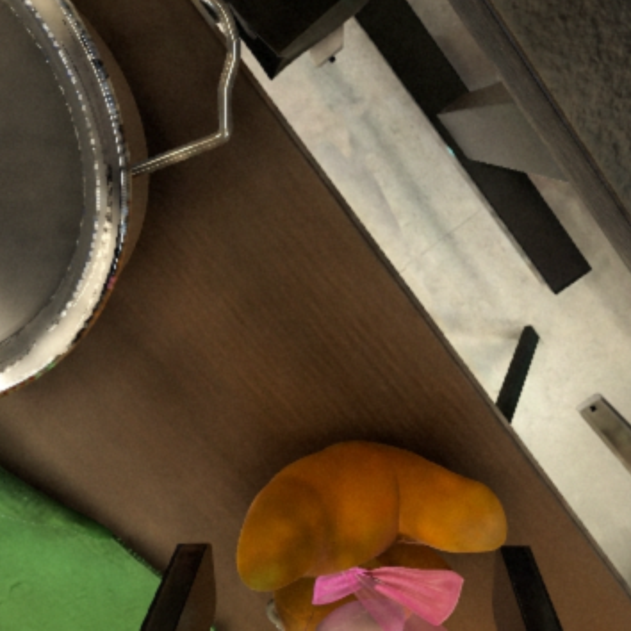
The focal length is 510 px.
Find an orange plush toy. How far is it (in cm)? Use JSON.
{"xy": [375, 576], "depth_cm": 12.0}
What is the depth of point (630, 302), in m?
0.89
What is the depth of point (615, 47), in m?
0.08
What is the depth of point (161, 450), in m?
0.14
